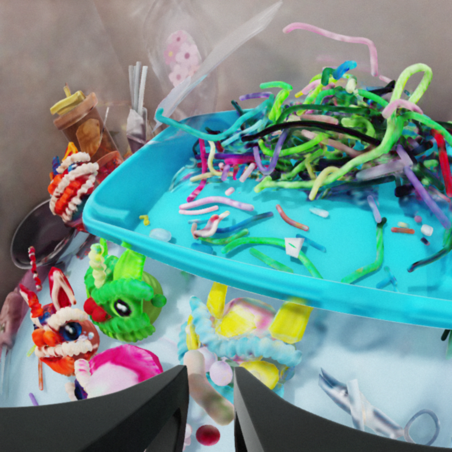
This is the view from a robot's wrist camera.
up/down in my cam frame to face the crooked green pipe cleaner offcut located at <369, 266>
Up
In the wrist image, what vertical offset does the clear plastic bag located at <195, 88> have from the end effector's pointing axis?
Up: 308mm
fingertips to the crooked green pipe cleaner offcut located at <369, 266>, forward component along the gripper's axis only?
85mm
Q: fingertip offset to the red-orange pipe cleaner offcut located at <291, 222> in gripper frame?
Right: 65mm, up: 57mm and forward: 139mm
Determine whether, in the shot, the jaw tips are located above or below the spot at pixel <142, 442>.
Above
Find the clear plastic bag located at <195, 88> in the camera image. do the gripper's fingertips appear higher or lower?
Lower
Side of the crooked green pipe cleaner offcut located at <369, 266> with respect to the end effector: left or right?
Right
